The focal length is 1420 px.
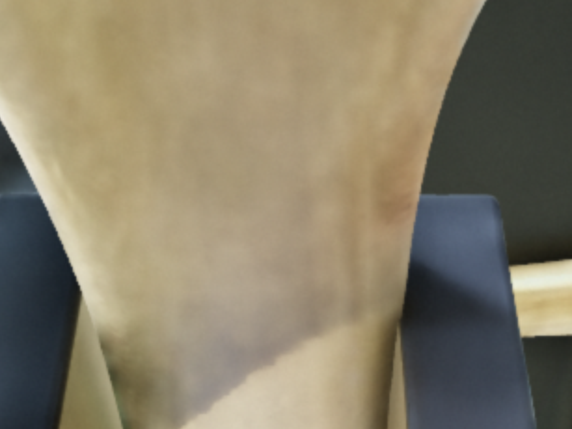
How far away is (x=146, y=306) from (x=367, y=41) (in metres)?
0.028

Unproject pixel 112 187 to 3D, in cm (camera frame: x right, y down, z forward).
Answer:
(-0.9, -0.1, 7.2)

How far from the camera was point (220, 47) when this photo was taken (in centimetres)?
6.2

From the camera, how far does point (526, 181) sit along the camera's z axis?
34.4 cm

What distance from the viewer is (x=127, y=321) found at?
8.5cm

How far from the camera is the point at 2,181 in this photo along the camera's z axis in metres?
0.212

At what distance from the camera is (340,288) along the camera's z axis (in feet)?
0.265

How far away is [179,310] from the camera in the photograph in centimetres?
8.3

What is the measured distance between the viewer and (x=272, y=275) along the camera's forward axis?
80 mm

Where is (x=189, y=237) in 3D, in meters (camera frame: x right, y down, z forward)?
(-0.005, 0.001, 0.076)

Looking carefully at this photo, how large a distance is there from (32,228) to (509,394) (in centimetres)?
3.3

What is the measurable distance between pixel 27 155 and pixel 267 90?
14 mm

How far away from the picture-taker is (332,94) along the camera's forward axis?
65 millimetres

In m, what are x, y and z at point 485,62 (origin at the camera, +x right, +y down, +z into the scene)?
(0.047, -0.036, 0.331)

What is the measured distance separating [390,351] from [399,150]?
2.4cm

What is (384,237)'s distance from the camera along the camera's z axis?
0.076 meters
